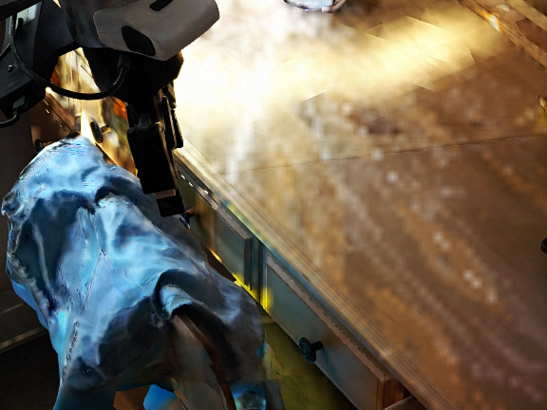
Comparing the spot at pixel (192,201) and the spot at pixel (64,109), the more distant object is the spot at pixel (64,109).
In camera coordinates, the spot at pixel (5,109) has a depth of 4.2 feet.
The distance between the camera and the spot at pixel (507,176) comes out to 6.3 feet.
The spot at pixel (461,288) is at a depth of 5.9 feet.
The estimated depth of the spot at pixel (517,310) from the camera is 5.8 feet.
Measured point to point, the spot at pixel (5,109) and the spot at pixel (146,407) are 2.4 feet apart.
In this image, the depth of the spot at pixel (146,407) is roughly 6.4 feet.
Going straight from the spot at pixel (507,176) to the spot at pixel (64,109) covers 2.3 feet.
